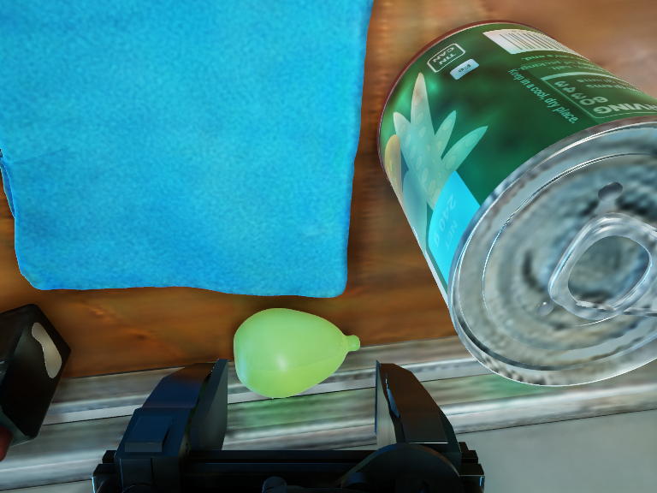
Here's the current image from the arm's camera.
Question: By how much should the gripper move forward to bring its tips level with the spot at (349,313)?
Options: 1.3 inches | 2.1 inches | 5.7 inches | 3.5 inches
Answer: 1.3 inches

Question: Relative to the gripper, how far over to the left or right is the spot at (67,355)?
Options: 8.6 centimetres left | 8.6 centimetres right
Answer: 8.6 centimetres left

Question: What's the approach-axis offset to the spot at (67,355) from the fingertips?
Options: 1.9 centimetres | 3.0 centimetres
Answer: 1.9 centimetres

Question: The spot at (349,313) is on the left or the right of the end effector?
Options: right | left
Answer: right

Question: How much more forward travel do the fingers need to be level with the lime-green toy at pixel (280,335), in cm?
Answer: 0.7 centimetres

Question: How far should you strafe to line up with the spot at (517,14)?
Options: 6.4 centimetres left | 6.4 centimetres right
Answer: 6.4 centimetres right

